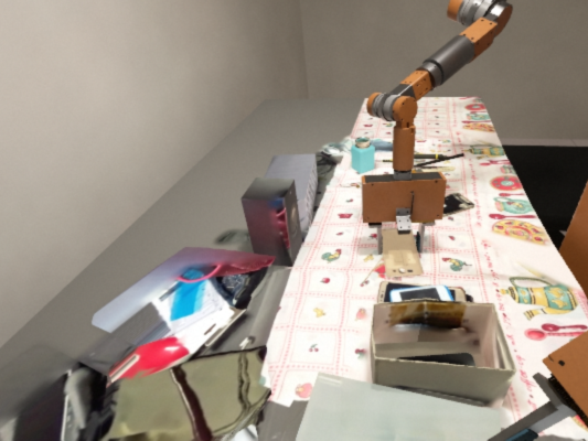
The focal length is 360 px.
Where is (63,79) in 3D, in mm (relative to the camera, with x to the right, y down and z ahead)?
(-582, -356, 932)

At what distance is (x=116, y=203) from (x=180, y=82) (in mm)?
549

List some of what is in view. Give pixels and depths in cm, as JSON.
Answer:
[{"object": "teal bottle", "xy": [367, 154], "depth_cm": 103.5}, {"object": "open cardboard box", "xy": [403, 318], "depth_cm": 55.5}]

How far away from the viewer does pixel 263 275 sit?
2.357 feet

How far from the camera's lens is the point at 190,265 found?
744 mm

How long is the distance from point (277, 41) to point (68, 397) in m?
2.230

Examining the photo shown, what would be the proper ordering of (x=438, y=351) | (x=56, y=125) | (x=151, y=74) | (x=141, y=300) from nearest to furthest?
(x=438, y=351)
(x=141, y=300)
(x=56, y=125)
(x=151, y=74)

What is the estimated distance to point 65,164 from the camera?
95.6 centimetres

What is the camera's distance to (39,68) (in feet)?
2.861

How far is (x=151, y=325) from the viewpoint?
65.4cm

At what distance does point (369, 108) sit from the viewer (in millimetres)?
686

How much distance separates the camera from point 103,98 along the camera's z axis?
3.448 feet

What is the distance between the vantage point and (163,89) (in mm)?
1294

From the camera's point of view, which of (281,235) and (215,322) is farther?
(281,235)

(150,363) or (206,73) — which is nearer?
(150,363)

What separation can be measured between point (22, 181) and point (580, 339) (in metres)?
1.048

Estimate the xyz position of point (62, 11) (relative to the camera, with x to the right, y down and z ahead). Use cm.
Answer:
(-57.4, -52.0, 91.5)

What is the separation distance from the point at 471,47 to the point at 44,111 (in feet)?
3.181
